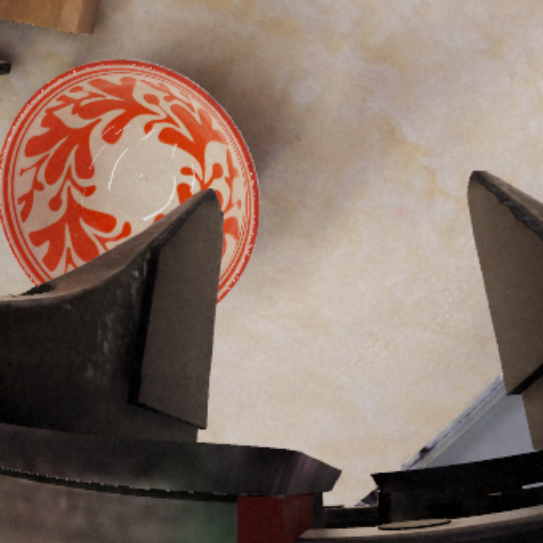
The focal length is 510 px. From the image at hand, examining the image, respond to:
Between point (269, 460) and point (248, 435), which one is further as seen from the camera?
point (248, 435)

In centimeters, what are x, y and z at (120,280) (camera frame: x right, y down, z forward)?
(-2.8, 0.2, 9.3)

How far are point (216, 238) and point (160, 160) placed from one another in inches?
4.35

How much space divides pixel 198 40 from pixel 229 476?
0.240 meters

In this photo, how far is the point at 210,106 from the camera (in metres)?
0.187

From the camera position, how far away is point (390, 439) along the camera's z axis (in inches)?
12.95

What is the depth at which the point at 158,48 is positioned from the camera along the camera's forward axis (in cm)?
23.4

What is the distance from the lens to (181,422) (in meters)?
0.119

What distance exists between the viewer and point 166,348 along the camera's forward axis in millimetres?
109

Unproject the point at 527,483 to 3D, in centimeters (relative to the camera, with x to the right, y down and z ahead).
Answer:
(3.8, 3.4, 6.9)

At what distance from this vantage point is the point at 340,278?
0.922ft

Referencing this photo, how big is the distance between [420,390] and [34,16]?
12.16 inches

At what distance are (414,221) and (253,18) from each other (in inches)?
5.33

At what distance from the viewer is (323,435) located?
326mm

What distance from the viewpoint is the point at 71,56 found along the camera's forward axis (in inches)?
9.26

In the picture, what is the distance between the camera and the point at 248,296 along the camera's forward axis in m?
0.286

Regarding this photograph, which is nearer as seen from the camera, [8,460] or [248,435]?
[8,460]

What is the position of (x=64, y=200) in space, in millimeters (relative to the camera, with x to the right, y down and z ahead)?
(-102, -32, 237)

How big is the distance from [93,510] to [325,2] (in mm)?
243

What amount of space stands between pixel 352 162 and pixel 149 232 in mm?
163
